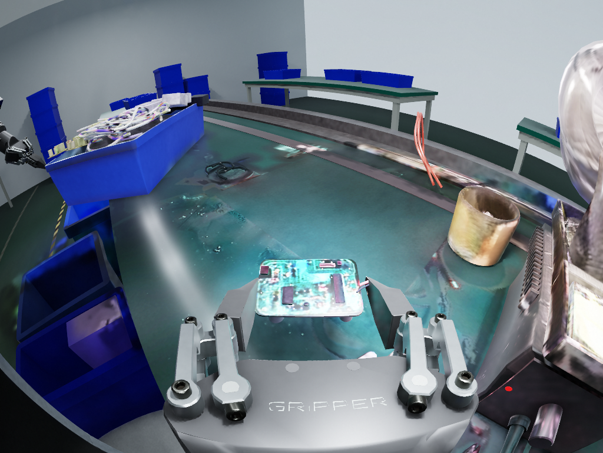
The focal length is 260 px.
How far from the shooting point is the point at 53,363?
0.504 m

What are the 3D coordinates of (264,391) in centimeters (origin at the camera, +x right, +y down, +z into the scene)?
(-1.1, 4.8, 6.5)

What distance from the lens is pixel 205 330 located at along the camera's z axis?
0.677ft

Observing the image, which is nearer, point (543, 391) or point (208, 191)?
point (543, 391)

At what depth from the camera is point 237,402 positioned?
0.179 ft

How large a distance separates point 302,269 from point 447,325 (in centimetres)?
10.0

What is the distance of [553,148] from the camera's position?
90.5 centimetres

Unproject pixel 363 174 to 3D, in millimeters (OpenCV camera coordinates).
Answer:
(109, -92, 445)

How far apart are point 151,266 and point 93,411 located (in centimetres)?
66.0

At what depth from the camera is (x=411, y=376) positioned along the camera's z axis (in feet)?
0.202

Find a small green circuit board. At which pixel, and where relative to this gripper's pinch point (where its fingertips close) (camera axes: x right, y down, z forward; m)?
(307, 284), offset (-0.003, 0.000, -0.014)

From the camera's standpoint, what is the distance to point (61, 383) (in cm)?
53.0

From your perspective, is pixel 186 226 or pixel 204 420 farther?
pixel 186 226

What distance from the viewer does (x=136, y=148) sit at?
14.50 inches

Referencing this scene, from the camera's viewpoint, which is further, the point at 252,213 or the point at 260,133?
the point at 260,133

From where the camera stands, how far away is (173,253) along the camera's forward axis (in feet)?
0.956

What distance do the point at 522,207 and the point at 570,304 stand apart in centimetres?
34.4

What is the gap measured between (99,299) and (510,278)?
94.3cm

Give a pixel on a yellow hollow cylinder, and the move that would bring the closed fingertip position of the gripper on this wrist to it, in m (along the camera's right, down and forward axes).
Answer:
[484, 228], offset (0.180, -0.033, 0.051)
